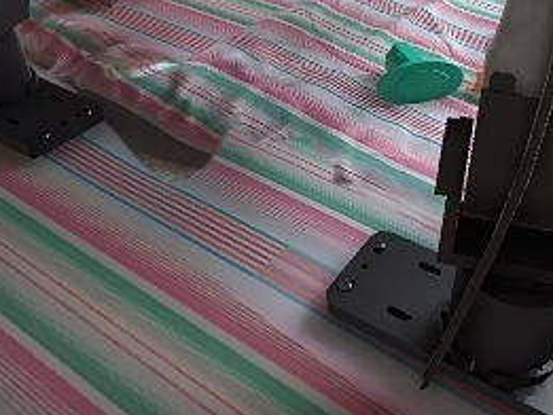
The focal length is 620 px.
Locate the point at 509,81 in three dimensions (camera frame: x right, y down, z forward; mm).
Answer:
(102, -54, 250)

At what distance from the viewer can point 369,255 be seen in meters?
0.389

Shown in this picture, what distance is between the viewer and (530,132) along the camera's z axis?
0.251 meters

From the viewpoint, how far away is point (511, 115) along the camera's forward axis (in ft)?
0.827

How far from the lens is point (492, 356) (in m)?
0.308

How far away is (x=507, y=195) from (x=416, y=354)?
0.116 meters

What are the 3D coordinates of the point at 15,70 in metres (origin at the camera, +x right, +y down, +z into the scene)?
(-0.206, -0.114, 0.538)

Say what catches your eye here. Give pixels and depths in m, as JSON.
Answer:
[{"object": "teal flanged tube", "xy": [401, 85], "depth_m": 0.522}]

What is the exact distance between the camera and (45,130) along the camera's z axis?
1.689ft

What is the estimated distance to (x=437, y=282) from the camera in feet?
1.208

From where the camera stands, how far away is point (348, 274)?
1.244 feet

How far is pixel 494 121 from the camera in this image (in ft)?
0.838

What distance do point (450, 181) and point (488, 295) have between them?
0.187 ft
